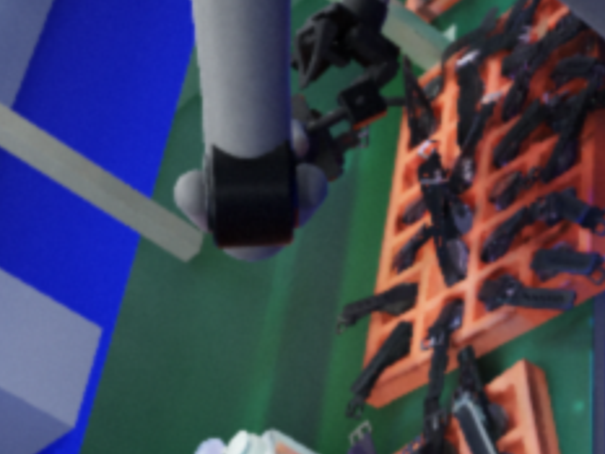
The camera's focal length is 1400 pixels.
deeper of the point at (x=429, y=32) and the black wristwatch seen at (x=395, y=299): the point at (x=429, y=32)
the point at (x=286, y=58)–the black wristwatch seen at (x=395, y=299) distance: 0.56 m
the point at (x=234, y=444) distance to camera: 1.52 m
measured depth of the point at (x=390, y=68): 1.62 m
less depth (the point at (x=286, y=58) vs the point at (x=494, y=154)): the point at (x=286, y=58)
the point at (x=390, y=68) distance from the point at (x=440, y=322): 0.33 m
